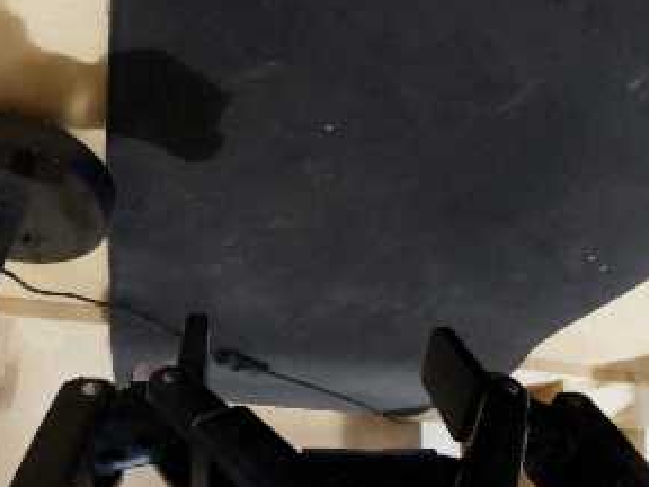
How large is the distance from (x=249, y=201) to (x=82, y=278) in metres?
0.16

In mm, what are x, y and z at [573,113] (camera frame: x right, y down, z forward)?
(122, -67, 228)

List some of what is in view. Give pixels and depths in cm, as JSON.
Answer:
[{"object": "black gooseneck desk lamp", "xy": [52, 210], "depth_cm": 24.3}]

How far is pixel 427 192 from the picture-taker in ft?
0.93

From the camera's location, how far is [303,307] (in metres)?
0.40

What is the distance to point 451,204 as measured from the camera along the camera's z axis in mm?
292

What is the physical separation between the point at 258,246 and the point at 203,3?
177mm

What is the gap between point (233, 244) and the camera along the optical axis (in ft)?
1.06

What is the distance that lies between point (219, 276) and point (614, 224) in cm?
27.4

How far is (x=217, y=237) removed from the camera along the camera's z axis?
0.31 metres

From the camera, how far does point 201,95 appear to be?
0.22 metres

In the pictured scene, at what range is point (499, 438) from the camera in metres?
0.10

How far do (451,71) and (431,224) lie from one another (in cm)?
11.8

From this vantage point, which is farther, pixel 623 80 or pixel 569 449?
pixel 623 80

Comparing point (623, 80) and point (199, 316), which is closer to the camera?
point (199, 316)

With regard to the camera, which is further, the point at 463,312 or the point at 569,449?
the point at 463,312

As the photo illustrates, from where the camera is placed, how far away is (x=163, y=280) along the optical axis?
14.03 inches

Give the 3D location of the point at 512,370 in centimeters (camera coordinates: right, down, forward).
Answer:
(20.2, 12.5, 50.6)
